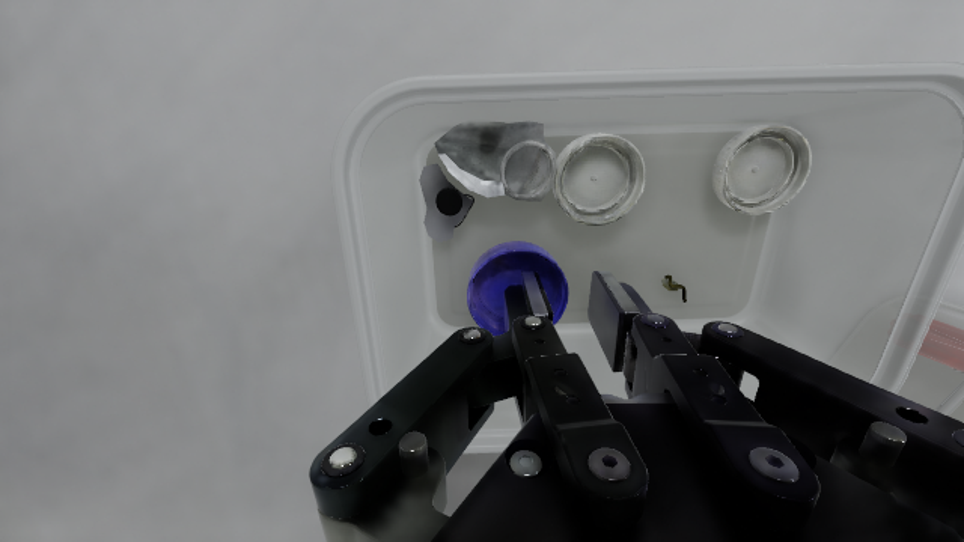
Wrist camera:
Q1. Fingertips to the small white cap near x=591, y=197, what's the distance?
A1. 39 millimeters

Q2. hmm, the white cap near x=774, y=169... left of my hand or right?
A2. right

Q3. The spot at x=74, y=401 sits on which side of the fingers, left or right?
A3. left

Q4. Which horizontal and vertical shift centers the end effector on the spot at x=38, y=80?
A4. 183 millimeters to the left, 77 millimeters up

Q5. Is the spot at x=273, y=134 to your left, gripper-wise? True or false?
A5. true

Q6. Distance from the jaw tips to the spot at x=74, y=401 along the approach axis?
A6. 7 millimeters

Q7. Distance from the jaw tips to the white cap near x=774, y=169 along the approach axis?
A7. 9 millimeters

